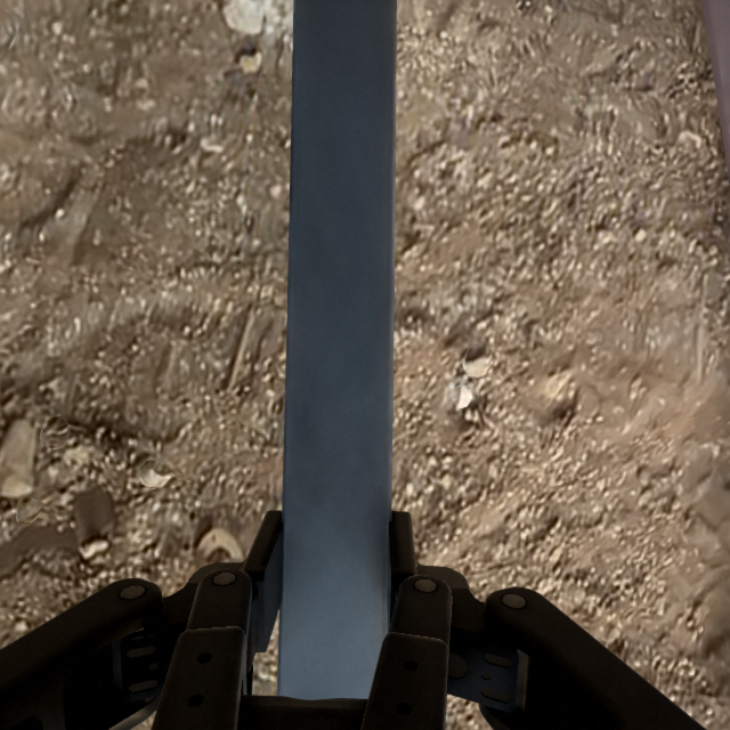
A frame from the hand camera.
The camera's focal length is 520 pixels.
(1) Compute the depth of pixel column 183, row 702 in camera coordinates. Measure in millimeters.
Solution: approx. 78 mm
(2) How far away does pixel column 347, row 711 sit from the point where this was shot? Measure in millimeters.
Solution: approx. 86 mm
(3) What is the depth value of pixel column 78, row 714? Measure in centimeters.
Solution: approx. 10.7 cm
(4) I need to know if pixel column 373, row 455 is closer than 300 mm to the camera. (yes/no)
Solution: yes
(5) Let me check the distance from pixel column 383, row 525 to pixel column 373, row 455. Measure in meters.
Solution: approx. 0.020 m
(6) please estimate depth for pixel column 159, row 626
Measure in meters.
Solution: approx. 0.109 m
